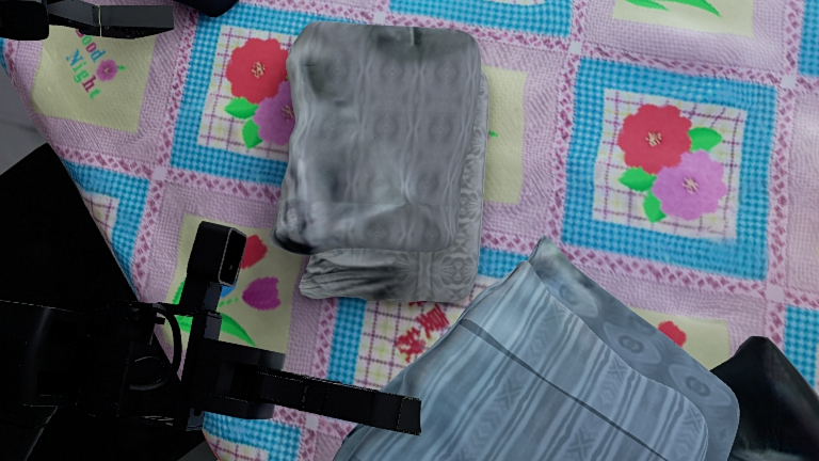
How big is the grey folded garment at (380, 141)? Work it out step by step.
True span ≈ 31.5 cm
Opposite edges: (370, 300), (388, 25)
Span in pixels = √((388 − 370)² + (300 − 25)²) = 276 px
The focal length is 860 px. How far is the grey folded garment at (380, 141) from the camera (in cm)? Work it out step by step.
Depth = focal length × true span / span in pixels = 860 × 31.5 / 276 = 98.2 cm
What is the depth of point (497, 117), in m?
0.986
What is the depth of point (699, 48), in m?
0.966
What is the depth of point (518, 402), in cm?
64.2
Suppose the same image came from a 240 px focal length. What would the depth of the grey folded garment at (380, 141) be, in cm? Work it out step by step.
Depth = focal length × true span / span in pixels = 240 × 31.5 / 276 = 27.4 cm
